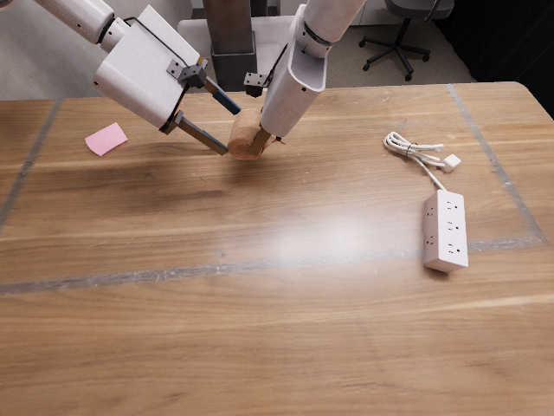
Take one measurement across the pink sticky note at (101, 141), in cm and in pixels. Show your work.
Physical size: about 7.9 cm
Edges: (90, 148), (121, 130)
Size in the image = sqrt((121 - 90)^2 + (148 - 130)^2) = 36 px
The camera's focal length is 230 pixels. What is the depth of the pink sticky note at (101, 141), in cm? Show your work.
Distance = focal length * physical size / size in the image = 230 * 7.9 / 36 = 50.5 cm
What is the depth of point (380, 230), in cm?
45.2
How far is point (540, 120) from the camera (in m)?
0.595
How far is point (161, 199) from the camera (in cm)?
47.7
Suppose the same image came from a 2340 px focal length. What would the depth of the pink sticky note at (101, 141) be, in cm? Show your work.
Distance = focal length * physical size / size in the image = 2340 * 7.9 / 36 = 513.5 cm
